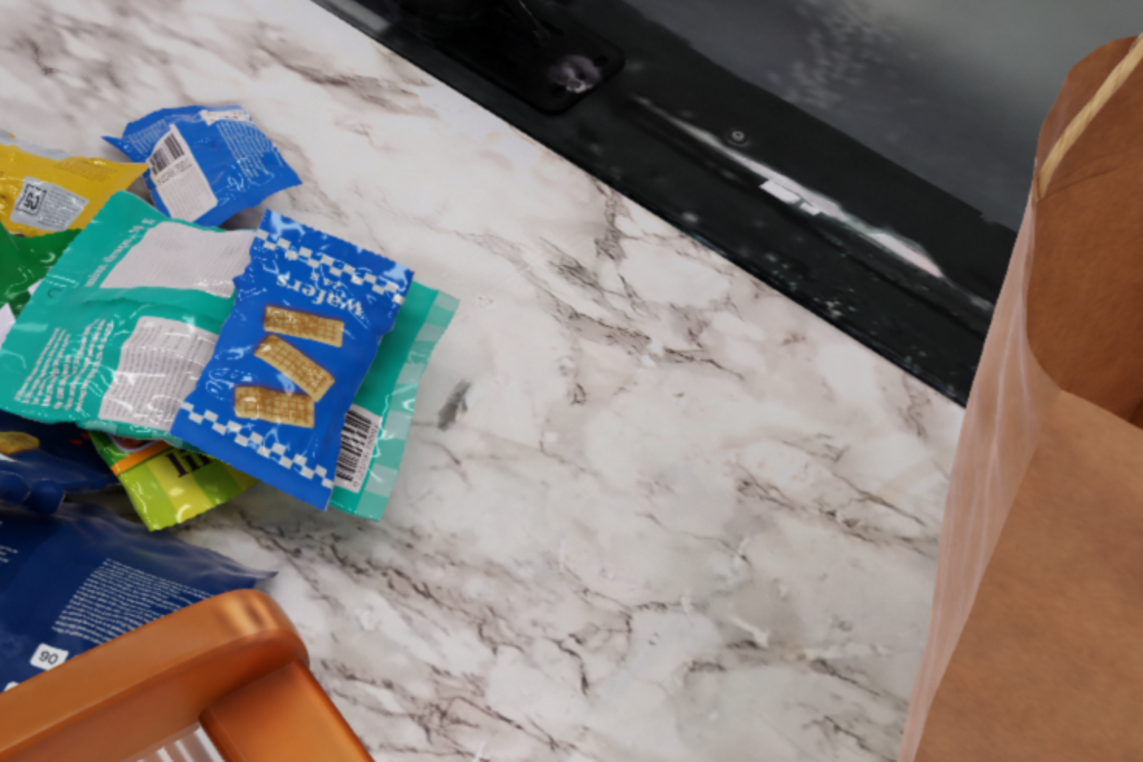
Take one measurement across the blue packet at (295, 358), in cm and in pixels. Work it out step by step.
True size ≈ 5.7 cm
Edge pixels: (221, 328), (359, 385)
Apparent size = √((359 − 221)² + (385 − 328)²) = 149 px
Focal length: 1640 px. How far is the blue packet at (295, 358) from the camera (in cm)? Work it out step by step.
Depth = focal length × true size ÷ apparent size = 1640 × 5.7 ÷ 149 = 62.7 cm
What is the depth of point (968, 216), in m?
0.88
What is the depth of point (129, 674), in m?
0.28
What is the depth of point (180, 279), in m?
0.67
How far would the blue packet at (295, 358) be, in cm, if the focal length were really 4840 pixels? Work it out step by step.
Depth = focal length × true size ÷ apparent size = 4840 × 5.7 ÷ 149 = 185.2 cm
